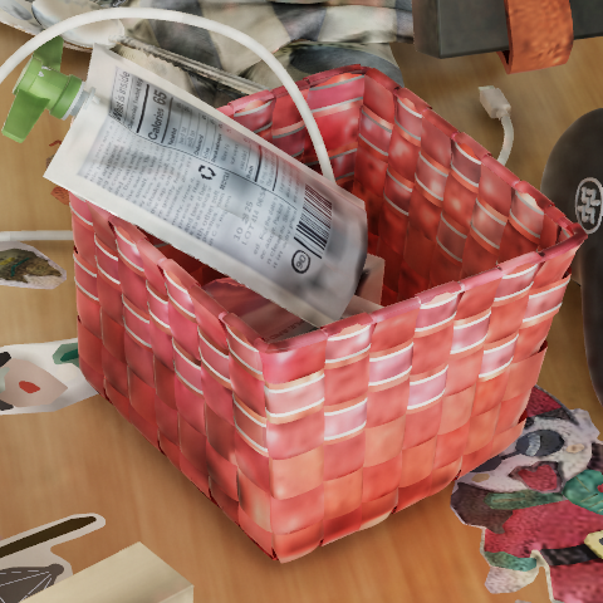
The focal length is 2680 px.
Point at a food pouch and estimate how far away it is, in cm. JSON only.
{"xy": [195, 192], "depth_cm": 86.7}
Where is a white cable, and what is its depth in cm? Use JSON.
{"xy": [171, 16], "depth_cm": 90.7}
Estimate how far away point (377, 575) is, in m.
0.850
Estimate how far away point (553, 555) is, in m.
0.861
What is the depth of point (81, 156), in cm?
85.8
